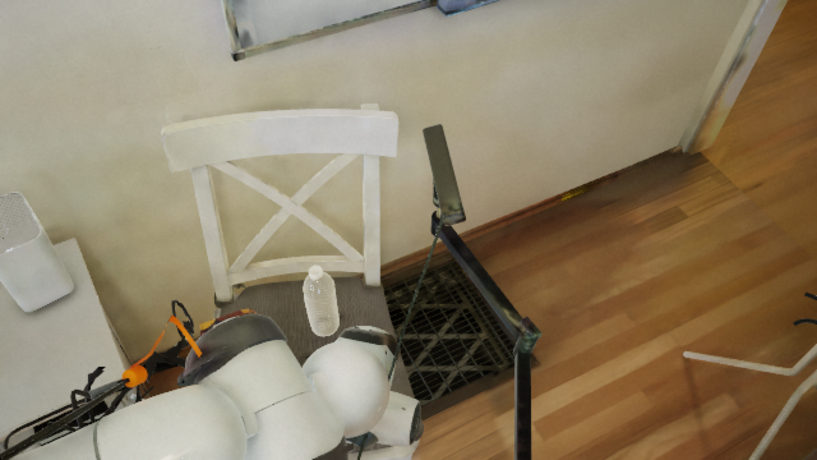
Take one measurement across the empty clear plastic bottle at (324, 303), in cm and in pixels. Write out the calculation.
True span ≈ 6.1 cm
Edge pixels: (306, 307), (336, 302)
Apparent span = sqrt((336 - 306)^2 + (307 - 302)^2) = 30 px
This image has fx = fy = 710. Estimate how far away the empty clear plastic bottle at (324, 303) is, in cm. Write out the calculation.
Distance = focal length * true span / apparent span = 710 * 6.1 / 30 = 144.4 cm
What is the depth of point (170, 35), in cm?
127.5
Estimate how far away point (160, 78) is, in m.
1.331
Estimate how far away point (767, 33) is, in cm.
222.9
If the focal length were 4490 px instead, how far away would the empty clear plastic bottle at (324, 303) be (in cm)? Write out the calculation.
Distance = focal length * true span / apparent span = 4490 * 6.1 / 30 = 913.0 cm
